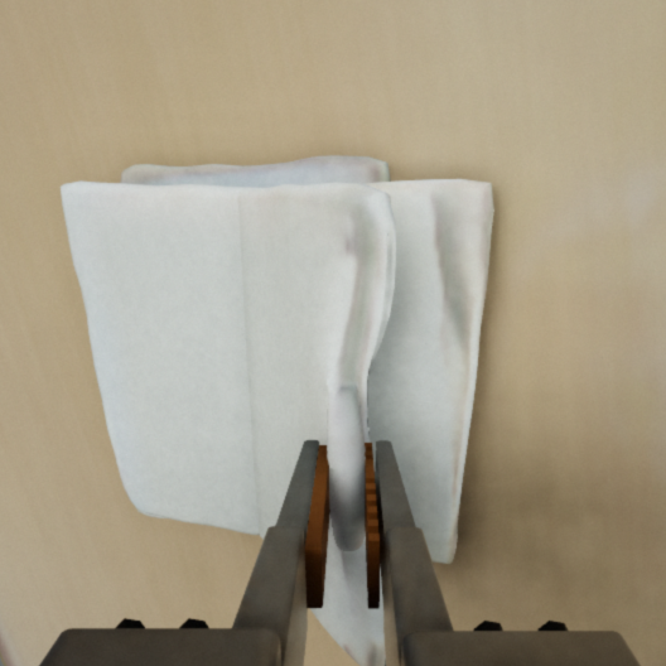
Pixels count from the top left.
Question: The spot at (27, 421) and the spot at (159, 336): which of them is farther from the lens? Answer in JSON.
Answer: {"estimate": "spot at (27, 421)"}

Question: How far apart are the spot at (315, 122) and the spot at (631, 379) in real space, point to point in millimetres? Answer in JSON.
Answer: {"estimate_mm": 142}

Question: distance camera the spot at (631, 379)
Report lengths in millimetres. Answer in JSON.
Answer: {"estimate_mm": 150}

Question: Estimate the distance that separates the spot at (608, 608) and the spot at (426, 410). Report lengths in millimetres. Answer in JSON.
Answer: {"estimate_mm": 110}

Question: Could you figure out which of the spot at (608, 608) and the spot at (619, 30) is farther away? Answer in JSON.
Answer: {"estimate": "spot at (608, 608)"}

